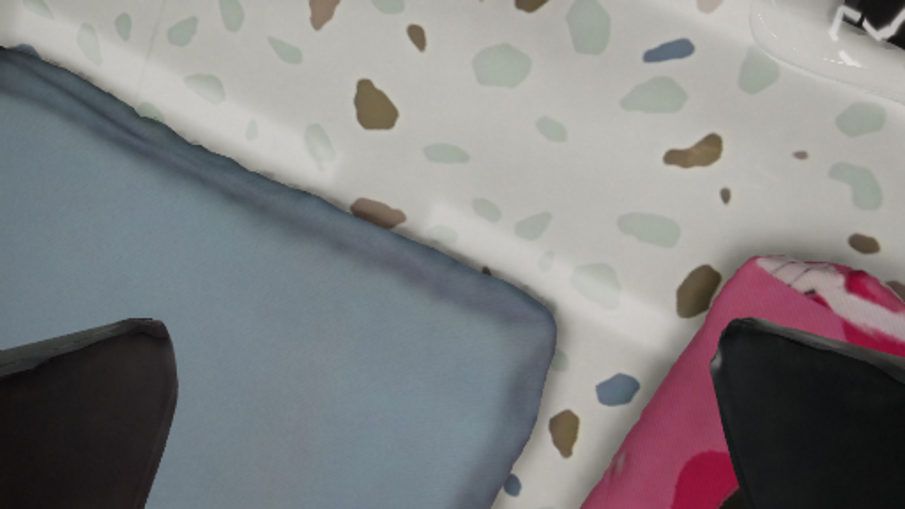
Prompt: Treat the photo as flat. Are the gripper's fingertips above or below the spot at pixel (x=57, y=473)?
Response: Above

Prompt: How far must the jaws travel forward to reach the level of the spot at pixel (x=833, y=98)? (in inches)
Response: ~5.4 inches

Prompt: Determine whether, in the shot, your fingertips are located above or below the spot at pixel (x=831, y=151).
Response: Below

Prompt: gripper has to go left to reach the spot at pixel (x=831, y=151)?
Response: No

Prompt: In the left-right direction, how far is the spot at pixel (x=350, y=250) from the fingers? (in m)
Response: Left: 0.037 metres

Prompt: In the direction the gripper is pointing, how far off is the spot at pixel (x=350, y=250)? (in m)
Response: ~0.131 metres

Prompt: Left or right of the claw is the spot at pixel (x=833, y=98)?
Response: Right

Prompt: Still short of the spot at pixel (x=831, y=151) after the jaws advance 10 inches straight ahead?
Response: No

